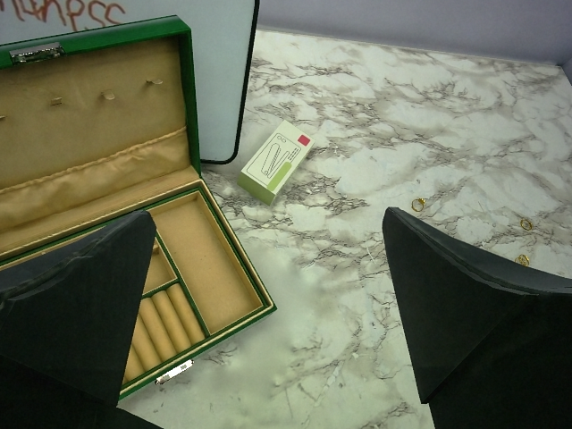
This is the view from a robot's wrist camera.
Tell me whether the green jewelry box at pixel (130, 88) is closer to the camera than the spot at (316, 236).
Yep
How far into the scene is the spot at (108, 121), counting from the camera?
Around 36.6 cm
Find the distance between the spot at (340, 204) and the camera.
Around 56.7 cm
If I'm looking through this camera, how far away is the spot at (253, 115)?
Around 59.2 cm
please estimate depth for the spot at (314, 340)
Around 47.4 cm
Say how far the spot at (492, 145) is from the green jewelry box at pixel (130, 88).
Around 61.0 cm
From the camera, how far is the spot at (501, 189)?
Around 66.6 cm
